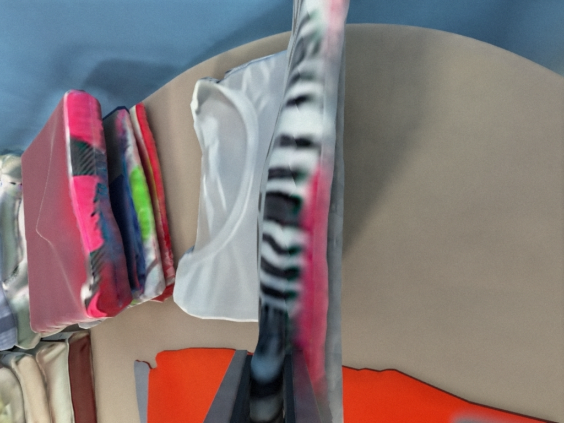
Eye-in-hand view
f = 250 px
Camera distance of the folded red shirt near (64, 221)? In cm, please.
About 27.2 centimeters.
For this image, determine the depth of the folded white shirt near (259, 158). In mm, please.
About 205 millimeters.
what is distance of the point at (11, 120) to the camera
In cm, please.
About 36.2 centimeters.
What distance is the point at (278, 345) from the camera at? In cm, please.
About 8.4 centimeters.
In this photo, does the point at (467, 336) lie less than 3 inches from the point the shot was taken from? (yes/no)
No.
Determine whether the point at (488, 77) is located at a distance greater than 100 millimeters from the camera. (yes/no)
Yes.
